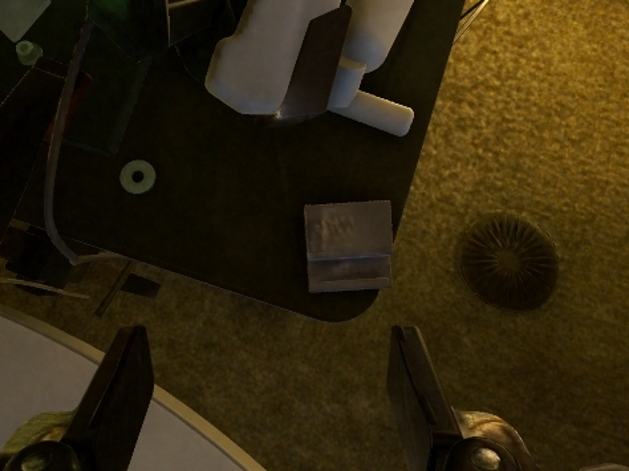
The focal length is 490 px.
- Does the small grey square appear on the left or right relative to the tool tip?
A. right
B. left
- A
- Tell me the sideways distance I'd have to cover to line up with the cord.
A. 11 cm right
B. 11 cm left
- B
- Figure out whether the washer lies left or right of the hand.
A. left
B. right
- A
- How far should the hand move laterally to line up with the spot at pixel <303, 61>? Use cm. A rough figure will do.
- 1 cm right
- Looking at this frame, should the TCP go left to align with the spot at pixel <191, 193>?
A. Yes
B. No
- A
